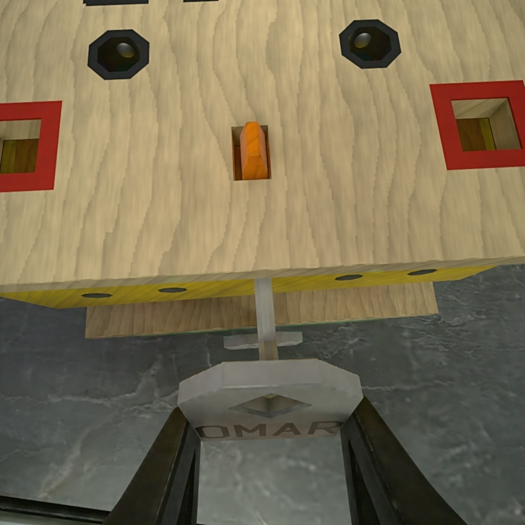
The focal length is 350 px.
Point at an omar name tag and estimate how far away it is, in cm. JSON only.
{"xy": [295, 404], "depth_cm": 7.6}
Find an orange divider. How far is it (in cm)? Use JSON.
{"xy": [251, 150], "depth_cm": 6.3}
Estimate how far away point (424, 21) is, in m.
0.078
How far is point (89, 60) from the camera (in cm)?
7.4
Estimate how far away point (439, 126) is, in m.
0.071
